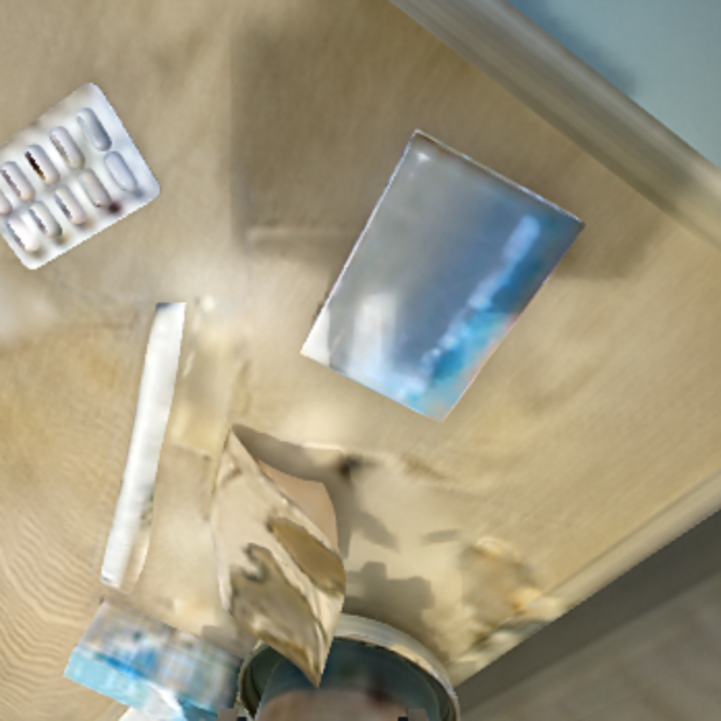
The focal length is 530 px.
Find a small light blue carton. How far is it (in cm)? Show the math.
Pixel: (139, 653)
Opposite edges: (81, 634), (233, 704)
Size in the image = sqrt((233 - 81)^2 + (704 - 634)^2) = 167 px
Real size: about 11.5 cm
Depth = focal length * real size / size in the image = 530 * 11.5 / 167 = 36.5 cm
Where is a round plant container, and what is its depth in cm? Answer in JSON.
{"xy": [417, 651], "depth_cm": 34.3}
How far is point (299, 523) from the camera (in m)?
0.273
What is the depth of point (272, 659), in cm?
38.2
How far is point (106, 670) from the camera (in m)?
0.355
